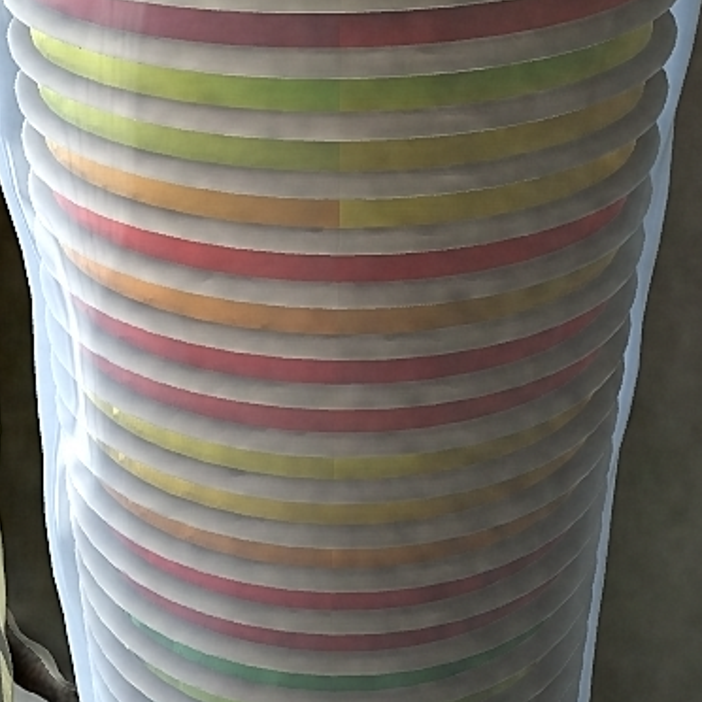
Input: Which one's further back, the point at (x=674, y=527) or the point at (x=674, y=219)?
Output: point at (x=674, y=527)
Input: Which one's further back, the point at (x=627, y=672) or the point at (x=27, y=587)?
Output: point at (x=27, y=587)
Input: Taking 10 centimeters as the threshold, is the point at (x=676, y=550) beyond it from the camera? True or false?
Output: true
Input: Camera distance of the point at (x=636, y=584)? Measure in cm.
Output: 22.4
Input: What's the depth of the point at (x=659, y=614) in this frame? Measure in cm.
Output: 22.5
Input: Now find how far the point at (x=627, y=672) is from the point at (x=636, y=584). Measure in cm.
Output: 2.4
